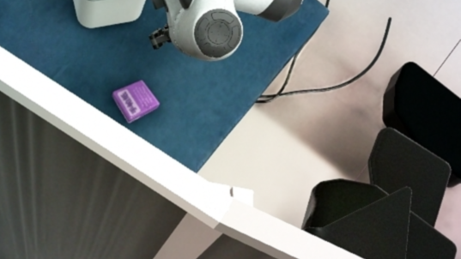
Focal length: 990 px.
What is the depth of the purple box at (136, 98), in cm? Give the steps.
Physical size: about 7.0 cm
Edge pixels: (119, 108), (150, 91)
Size in the image = sqrt((150 - 119)^2 + (108 - 91)^2) = 35 px
Depth = focal length * physical size / size in the image = 990 * 7.0 / 35 = 198.0 cm
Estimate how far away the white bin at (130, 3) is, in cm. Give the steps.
Physical size: about 13.4 cm
Edge pixels: (74, 6), (143, 6)
Size in the image = 143 - 74 = 69 px
Depth = focal length * physical size / size in the image = 990 * 13.4 / 69 = 192.3 cm
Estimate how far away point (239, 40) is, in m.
1.421
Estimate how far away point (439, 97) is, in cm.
269.2
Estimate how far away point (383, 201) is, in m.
2.050
